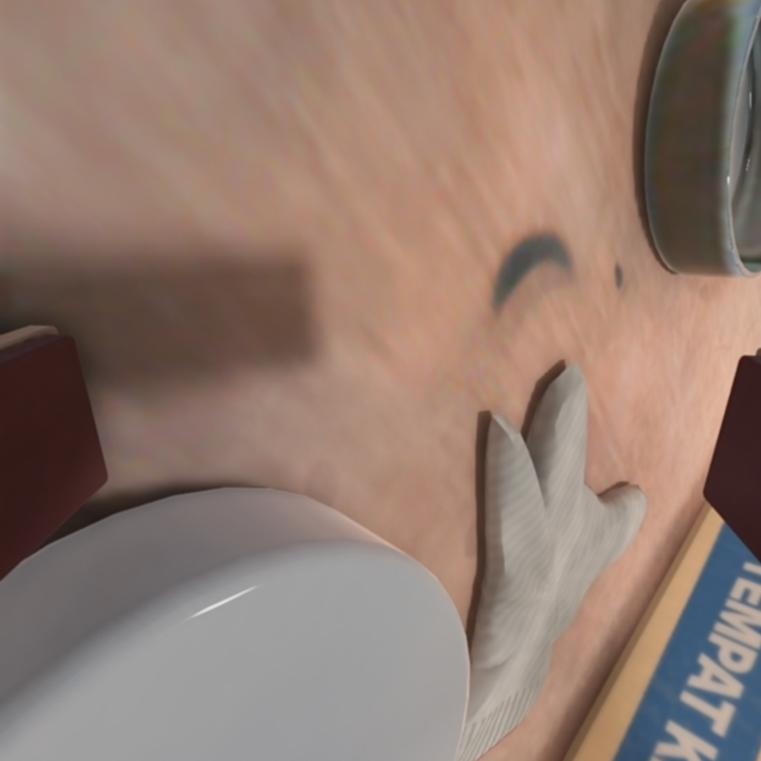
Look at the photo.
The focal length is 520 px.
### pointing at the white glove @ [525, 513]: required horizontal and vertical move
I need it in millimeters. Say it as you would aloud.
right: thirty-four millimetres; down: seventy millimetres

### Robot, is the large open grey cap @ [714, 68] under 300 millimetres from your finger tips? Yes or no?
yes

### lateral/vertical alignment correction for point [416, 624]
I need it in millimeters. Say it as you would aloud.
right: zero millimetres; down: fifty-three millimetres

